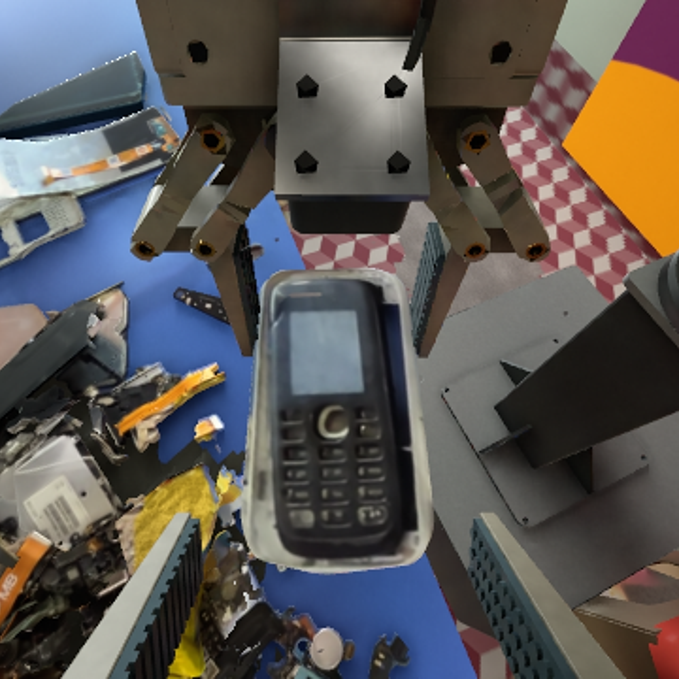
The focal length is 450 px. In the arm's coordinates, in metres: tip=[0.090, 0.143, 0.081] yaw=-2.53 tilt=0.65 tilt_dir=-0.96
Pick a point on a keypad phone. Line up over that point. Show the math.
Keypad phone: at (370, 476)
Where the gripper would land: (332, 524)
Offset right in the picture ≈ 0.014 m
Offset up in the picture ≈ 0.016 m
Picture right, in the arm's axes = (cos(yaw), sin(yaw)) = (cos(-2.53), sin(-2.53)) = (-0.819, -0.574)
Picture up, in the arm's axes = (-sin(yaw), cos(yaw)) = (0.574, -0.819)
Move = offset right * picture right + offset up * picture up = 0.014 * (-0.819, -0.574) + 0.016 * (0.574, -0.819) = (-0.002, -0.021) m
Goal = tip + move = (0.090, 0.143) + (-0.002, -0.021) = (0.088, 0.122) m
Distance to move = sqrt((-0.002)^2 + (-0.021)^2) = 0.021 m
Already lined up (within 0.02 m)? 0.021 >= 0.02, so no
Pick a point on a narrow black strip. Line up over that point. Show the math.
Narrow black strip: at (195, 298)
Where the gripper would land: (332, 524)
Offset right in the picture ≈ -0.096 m
Offset up in the picture ≈ 0.159 m
Picture right, in the arm's axes = (cos(yaw), sin(yaw)) = (cos(-2.53), sin(-2.53)) = (-0.819, -0.574)
Picture up, in the arm's axes = (-sin(yaw), cos(yaw)) = (0.574, -0.819)
Move = offset right * picture right + offset up * picture up = -0.096 * (-0.819, -0.574) + 0.159 * (0.574, -0.819) = (0.170, -0.075) m
Goal = tip + move = (0.090, 0.143) + (0.170, -0.075) = (0.260, 0.068) m
Distance to move = sqrt(0.170^2 + (-0.075)^2) = 0.186 m
Already lined up (within 0.02 m)? 0.186 >= 0.02, so no
